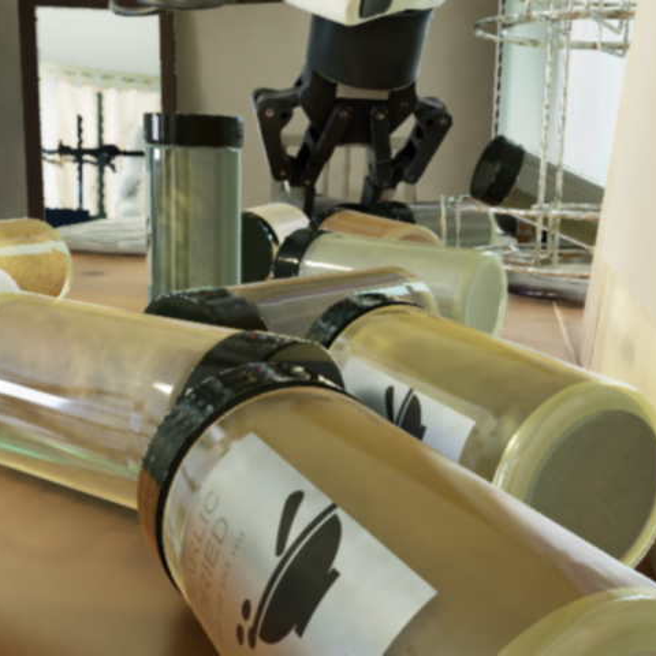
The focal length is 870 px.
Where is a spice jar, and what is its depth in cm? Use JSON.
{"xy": [69, 420], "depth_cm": 17.9}
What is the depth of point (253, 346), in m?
0.170
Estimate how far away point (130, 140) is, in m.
2.304
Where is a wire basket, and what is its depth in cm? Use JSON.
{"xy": [554, 282], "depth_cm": 49.5}
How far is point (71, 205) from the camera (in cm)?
229.5
